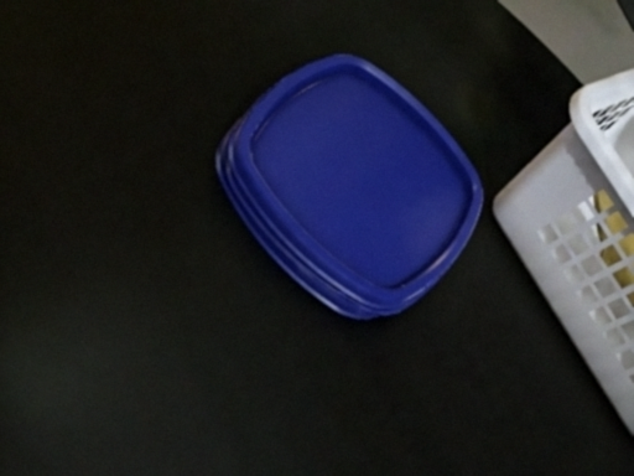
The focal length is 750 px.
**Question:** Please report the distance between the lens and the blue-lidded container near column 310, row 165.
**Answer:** 50.8 centimetres

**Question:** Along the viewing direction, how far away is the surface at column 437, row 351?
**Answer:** 52.0 centimetres

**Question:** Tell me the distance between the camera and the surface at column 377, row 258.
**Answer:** 50.0 centimetres

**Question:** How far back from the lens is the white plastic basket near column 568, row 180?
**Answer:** 53.1 centimetres

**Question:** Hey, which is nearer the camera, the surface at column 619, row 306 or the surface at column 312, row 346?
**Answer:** the surface at column 312, row 346

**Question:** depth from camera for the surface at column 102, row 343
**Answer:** 41.8 centimetres

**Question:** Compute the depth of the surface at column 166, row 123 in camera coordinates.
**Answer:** 50.0 centimetres

